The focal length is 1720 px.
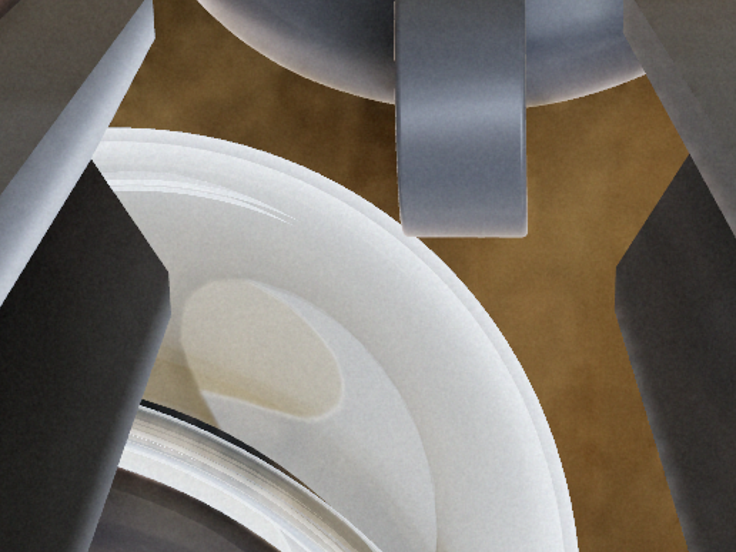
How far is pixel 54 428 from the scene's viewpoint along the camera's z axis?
0.084 m

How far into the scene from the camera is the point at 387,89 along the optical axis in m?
0.164

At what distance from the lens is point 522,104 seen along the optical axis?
0.128m

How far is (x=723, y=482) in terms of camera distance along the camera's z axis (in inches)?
3.12

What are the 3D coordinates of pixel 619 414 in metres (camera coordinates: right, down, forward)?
(0.037, 0.020, 0.253)

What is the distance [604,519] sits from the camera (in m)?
0.256

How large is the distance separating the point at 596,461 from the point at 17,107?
185mm

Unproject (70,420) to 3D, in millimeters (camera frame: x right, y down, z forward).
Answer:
(-15, 7, 86)

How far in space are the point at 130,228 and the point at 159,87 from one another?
14.0 cm

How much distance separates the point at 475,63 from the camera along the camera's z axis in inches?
4.98

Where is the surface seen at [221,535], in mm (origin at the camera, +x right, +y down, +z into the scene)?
(-11, 20, 136)

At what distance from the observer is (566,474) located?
0.255 meters

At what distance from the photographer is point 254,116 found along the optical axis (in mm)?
247

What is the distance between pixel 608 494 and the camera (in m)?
0.255

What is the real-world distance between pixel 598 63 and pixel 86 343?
7.9cm
